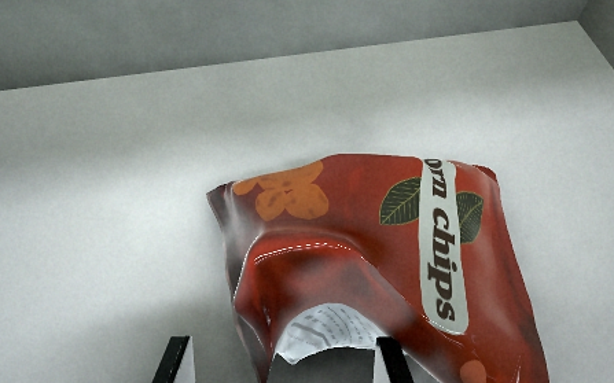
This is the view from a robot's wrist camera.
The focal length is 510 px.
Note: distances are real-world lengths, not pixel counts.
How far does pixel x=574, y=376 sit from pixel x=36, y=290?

247 mm

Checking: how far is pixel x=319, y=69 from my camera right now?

326 mm

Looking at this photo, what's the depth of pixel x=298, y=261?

159 mm

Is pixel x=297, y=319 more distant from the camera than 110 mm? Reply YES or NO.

YES

